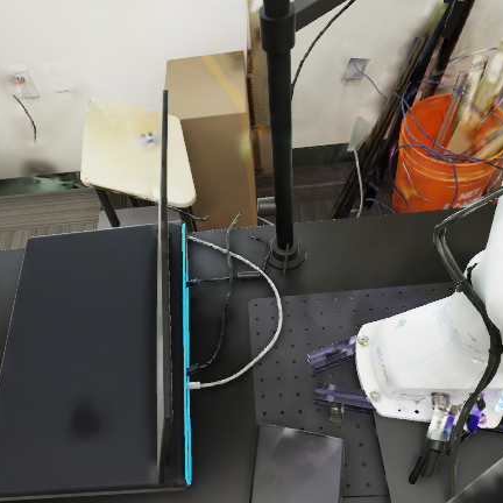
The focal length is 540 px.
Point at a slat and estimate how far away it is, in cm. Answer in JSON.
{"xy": [497, 64], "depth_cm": 156.4}
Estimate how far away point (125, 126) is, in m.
1.509
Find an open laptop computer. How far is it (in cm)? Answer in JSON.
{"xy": [121, 285], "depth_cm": 91.2}
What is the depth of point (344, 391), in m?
0.758
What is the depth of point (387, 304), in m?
0.850
